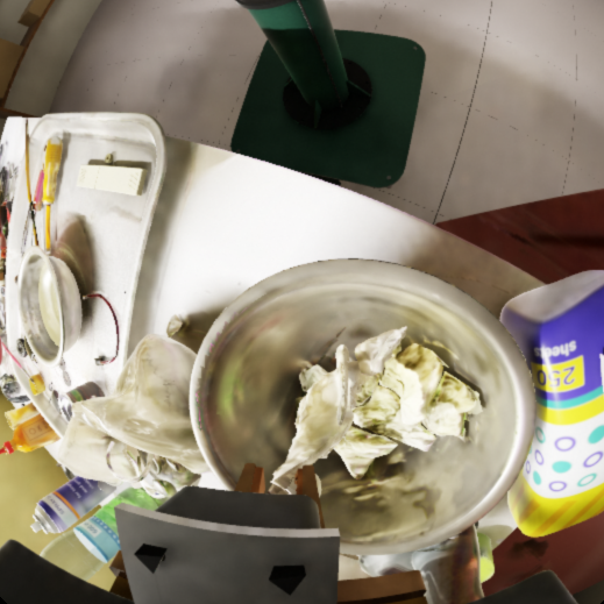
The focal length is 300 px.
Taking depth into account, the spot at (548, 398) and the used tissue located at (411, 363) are 9 cm apart.
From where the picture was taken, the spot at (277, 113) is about 72 cm away.
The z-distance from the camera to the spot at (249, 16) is 89 cm.
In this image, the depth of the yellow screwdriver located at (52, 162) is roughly 25 cm.
